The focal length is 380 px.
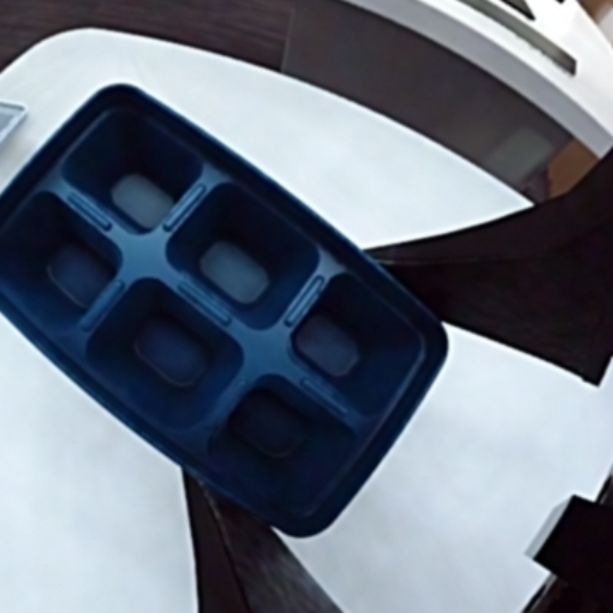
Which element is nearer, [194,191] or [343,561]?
[194,191]

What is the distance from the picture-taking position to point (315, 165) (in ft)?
0.726

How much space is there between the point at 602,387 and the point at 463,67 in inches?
14.78

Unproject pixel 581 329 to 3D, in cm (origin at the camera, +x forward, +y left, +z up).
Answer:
(6.7, -6.0, -0.5)

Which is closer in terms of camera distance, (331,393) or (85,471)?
(331,393)

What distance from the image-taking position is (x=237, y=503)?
0.074 metres

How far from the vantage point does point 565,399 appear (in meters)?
0.214

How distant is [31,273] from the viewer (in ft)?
0.284

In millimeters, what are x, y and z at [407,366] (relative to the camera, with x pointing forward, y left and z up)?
(98, -27, -16)

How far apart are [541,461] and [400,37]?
1.464 ft

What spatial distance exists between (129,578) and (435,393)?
0.171 metres

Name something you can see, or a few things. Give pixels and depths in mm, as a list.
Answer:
- dark blue ice cube tray [132, 286]: 79 mm

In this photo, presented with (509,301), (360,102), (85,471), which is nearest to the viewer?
(509,301)

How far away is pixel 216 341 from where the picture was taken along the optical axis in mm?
96

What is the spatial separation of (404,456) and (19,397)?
186 millimetres

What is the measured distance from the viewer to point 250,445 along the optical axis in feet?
0.349

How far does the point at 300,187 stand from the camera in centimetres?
21.2

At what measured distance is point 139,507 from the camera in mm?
134
